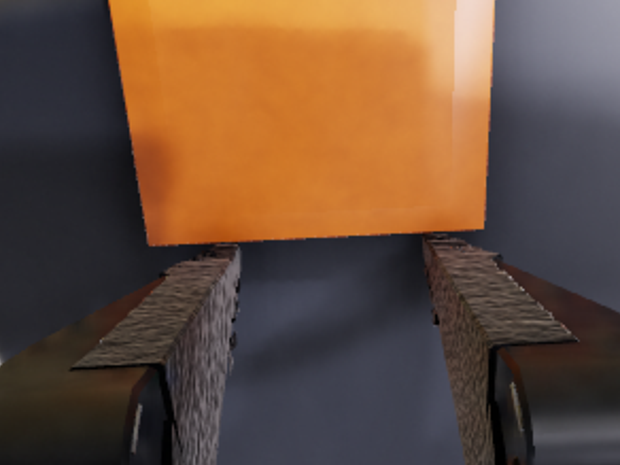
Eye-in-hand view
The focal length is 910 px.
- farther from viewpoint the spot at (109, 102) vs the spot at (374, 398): spot at (374, 398)
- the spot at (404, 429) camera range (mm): 205
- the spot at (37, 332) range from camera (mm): 190
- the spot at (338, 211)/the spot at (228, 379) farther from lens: spot at (228, 379)
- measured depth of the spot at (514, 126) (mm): 166
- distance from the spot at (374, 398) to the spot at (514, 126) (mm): 70
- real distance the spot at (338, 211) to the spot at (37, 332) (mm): 69
